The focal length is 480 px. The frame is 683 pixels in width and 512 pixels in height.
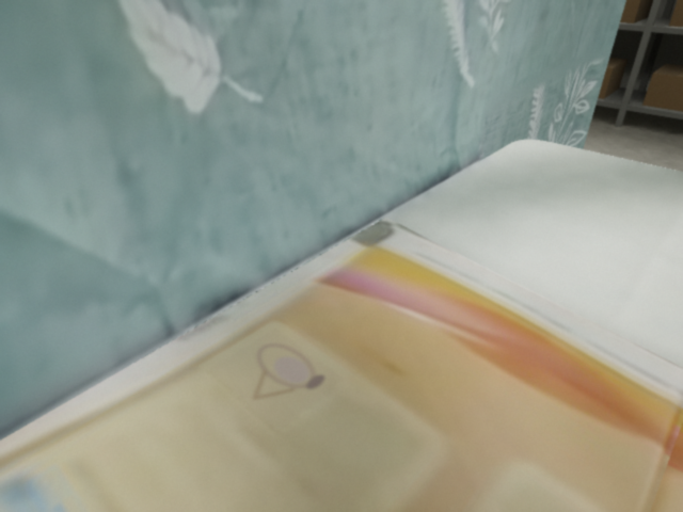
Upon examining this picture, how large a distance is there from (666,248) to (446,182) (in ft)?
0.548

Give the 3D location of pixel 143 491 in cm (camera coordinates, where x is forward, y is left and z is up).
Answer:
(15.9, 6.6, -7.8)

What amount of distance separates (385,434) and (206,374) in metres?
0.077

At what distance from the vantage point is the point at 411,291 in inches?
9.88

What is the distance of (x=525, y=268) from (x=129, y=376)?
0.765 feet

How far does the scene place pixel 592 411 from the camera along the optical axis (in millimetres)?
197

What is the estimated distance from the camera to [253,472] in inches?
6.57

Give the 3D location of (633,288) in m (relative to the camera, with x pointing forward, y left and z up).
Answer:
(0.284, -0.173, -0.019)

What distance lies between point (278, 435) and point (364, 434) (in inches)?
1.28

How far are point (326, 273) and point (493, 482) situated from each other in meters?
0.130

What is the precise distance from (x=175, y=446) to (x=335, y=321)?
3.49 inches

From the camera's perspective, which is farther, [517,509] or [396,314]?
[396,314]

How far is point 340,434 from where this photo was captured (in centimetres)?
18.1

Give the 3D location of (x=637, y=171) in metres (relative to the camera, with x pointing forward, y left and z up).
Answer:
(0.433, -0.268, 0.077)

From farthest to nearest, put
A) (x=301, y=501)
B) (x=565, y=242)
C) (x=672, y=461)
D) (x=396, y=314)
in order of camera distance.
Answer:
(x=565, y=242) → (x=396, y=314) → (x=672, y=461) → (x=301, y=501)

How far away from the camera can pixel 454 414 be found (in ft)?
0.629

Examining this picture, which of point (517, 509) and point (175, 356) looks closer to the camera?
point (517, 509)

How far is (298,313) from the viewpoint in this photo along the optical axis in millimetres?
232

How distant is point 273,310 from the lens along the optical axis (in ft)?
0.763

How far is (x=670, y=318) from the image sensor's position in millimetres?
261

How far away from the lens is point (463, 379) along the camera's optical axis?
20.6 centimetres

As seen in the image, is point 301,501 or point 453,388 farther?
point 453,388

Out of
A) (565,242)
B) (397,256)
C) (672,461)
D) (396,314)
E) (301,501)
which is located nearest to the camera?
(301,501)
